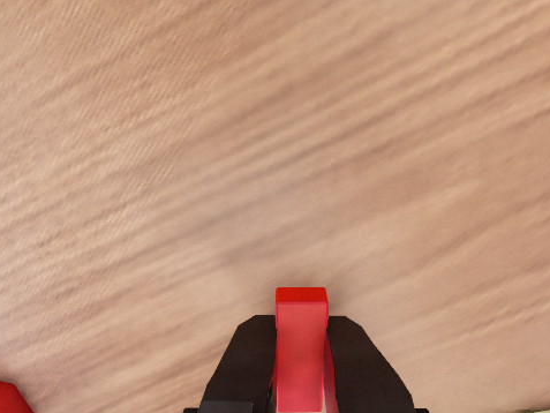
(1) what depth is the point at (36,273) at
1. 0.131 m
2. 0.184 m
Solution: 1
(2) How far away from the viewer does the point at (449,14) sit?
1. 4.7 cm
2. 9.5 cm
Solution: 2
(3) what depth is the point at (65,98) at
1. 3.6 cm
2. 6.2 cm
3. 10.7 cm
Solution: 3
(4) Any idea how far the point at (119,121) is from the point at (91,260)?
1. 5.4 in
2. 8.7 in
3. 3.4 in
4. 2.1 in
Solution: 4
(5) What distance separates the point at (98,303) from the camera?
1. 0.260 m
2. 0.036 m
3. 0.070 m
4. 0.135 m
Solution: 4
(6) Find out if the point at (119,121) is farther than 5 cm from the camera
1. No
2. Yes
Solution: 2
